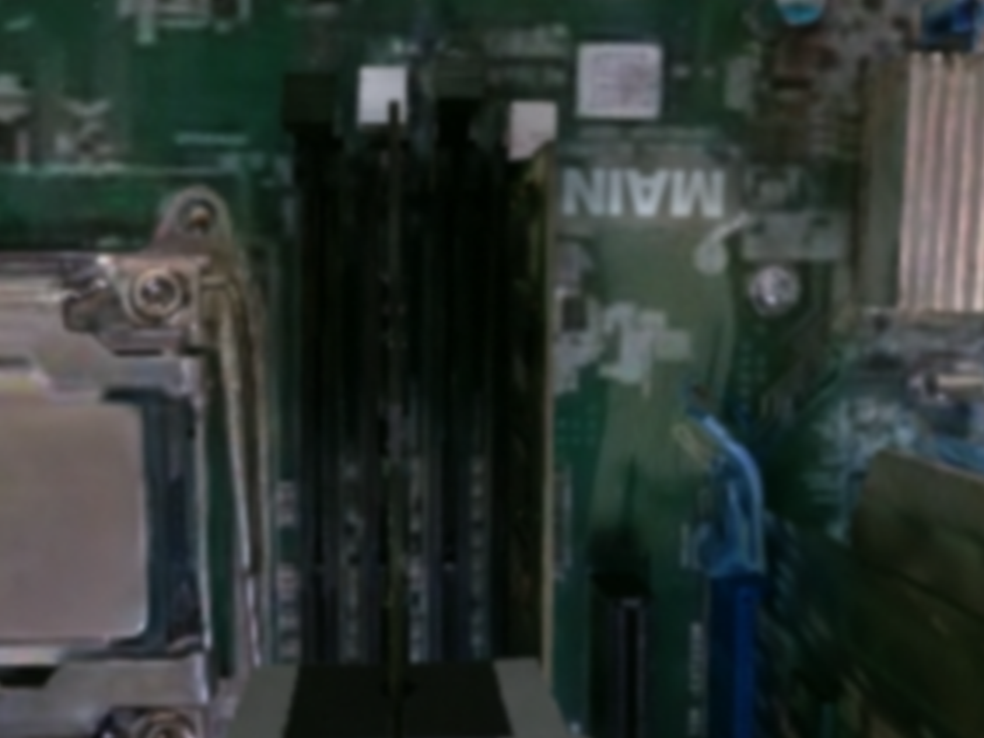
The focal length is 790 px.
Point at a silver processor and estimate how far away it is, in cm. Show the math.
Location: (22, 501)
Opposite edges: (13, 377), (25, 664)
Apparent size = sqrt((25 - 13)**2 + (664 - 377)**2) = 287 px
Real size ~ 4.6 cm
Distance = focal length * real size / apparent size = 790 * 4.6 / 287 = 12.7 cm
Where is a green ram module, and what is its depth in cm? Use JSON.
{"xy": [534, 606], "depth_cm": 10.3}
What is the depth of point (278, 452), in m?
0.127
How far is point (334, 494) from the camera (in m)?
0.122
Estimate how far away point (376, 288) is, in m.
0.120
